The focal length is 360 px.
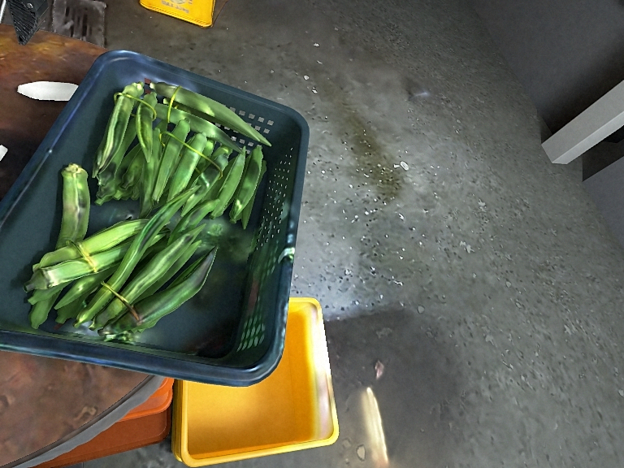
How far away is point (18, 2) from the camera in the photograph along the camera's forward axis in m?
0.342

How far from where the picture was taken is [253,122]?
495 millimetres

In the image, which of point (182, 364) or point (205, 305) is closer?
point (182, 364)

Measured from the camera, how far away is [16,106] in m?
0.450

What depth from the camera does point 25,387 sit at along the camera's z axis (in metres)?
0.325

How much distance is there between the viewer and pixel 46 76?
0.485 m

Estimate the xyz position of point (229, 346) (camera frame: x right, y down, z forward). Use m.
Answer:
(-0.091, 0.124, 0.401)

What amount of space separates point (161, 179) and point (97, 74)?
0.475ft

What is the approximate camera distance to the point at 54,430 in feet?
1.045

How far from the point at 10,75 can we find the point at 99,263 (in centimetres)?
32.3

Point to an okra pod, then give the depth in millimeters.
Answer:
(75, 214), 355 millimeters

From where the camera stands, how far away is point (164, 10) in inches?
70.50

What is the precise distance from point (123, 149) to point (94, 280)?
0.158 m

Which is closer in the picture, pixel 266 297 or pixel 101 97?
pixel 266 297

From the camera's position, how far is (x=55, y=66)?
498 mm

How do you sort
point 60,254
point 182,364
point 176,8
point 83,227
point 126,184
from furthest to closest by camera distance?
point 176,8 > point 126,184 > point 83,227 > point 60,254 > point 182,364

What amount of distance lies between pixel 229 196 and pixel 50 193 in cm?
17.6

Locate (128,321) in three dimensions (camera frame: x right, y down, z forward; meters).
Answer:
(-0.163, 0.078, 0.324)
